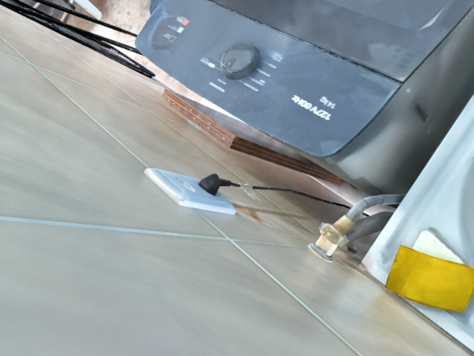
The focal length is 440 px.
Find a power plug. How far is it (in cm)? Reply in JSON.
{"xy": [212, 184], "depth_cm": 61.7}
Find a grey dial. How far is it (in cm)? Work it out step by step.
Position in the image: (242, 64)
Edges: (221, 61), (259, 61)
Size in the image = 259 - 221 = 38 px
True size: about 7.5 cm
Depth = focal length * true size / size in the image = 440 * 7.5 / 38 = 86.8 cm
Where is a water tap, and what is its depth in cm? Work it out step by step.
Position in the image: (332, 235)
Edges: (317, 255), (347, 216)
Size in the image = sqrt((347 - 317)^2 + (255 - 216)^2) = 49 px
True size: about 7.5 cm
Depth = focal length * true size / size in the image = 440 * 7.5 / 49 = 67.3 cm
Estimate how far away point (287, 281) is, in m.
0.497
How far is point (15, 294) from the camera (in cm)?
23.9
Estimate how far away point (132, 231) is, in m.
0.394
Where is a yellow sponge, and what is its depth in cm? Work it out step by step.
Position in the image: (434, 281)
Edges: (424, 305), (438, 258)
Size in the image = sqrt((438 - 424)^2 + (305 - 258)^2) = 49 px
True size: about 7.5 cm
Depth = focal length * true size / size in the image = 440 * 7.5 / 49 = 67.3 cm
